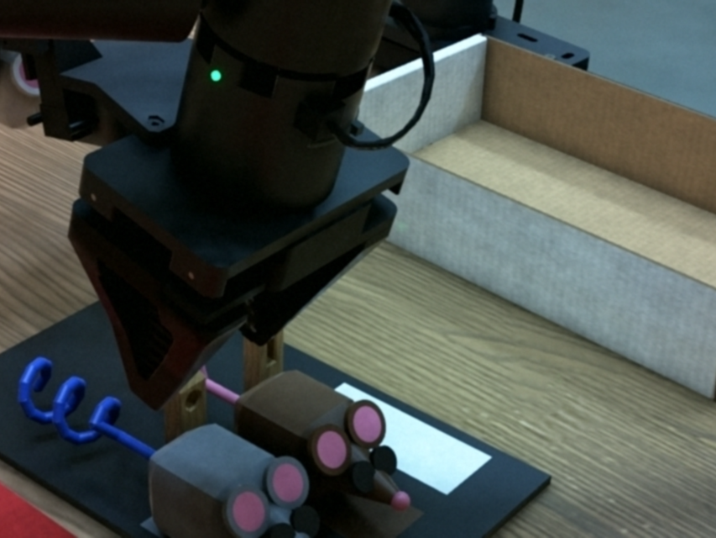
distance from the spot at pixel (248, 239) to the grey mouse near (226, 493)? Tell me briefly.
~14.2 cm

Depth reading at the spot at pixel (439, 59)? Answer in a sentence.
The spot at pixel (439, 59) sits about 90.5 cm away.

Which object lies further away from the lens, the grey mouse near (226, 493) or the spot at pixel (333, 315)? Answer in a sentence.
The spot at pixel (333, 315) is more distant.

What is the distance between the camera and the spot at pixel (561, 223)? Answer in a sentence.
I'd estimate 73.7 cm.

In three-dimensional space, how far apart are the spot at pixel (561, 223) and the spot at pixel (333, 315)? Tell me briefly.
roughly 12.5 cm

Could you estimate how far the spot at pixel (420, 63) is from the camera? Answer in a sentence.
The depth is 89.7 cm.

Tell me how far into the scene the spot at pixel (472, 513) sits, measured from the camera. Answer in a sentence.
The spot at pixel (472, 513) sits about 62.9 cm away.

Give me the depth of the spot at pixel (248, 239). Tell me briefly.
Somewhere near 47.2 cm.

